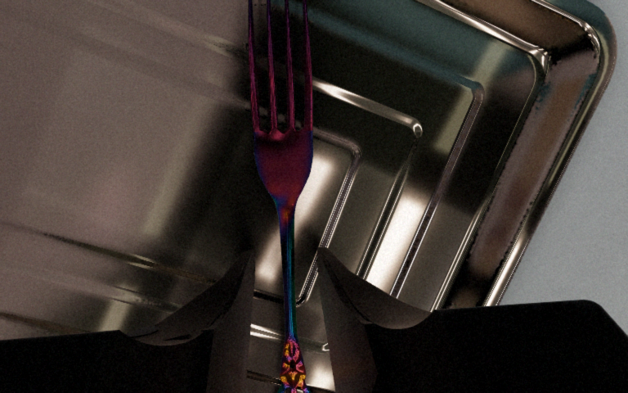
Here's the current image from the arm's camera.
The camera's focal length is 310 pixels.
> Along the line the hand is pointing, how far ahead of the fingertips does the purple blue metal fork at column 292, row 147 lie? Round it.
~3 cm
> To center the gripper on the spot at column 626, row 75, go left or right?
right
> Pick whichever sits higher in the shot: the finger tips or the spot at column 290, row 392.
the finger tips
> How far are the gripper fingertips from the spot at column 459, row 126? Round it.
~10 cm
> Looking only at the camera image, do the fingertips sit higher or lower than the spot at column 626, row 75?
lower
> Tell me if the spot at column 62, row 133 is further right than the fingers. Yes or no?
no
